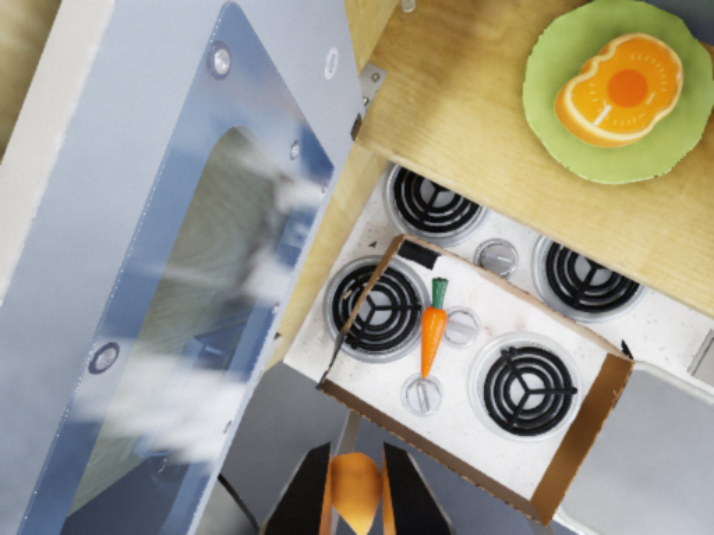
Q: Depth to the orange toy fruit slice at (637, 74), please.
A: 181 mm
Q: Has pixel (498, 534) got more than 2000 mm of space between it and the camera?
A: no
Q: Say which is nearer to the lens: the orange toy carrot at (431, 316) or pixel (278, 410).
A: the orange toy carrot at (431, 316)
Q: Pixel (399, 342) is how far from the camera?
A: 433 mm
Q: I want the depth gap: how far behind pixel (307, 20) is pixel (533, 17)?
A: 100 mm
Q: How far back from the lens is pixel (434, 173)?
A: 207 mm
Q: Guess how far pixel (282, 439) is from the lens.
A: 1086 mm
